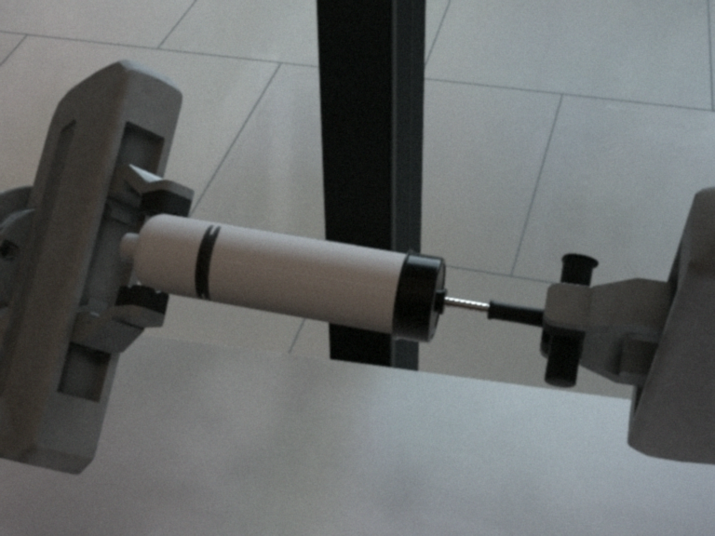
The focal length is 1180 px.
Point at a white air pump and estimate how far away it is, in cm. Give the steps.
Position in the image: (378, 277)
Edges: (326, 321), (338, 242)
Size in pixels = √((338 − 326)² + (321 − 242)²) = 80 px
True size ≈ 3.4 cm
Distance from the camera = focal length × true size ÷ size in pixels = 1180 × 3.4 ÷ 80 = 50.1 cm
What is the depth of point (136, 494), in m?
0.749
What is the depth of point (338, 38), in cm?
82.3
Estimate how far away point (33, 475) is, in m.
0.763
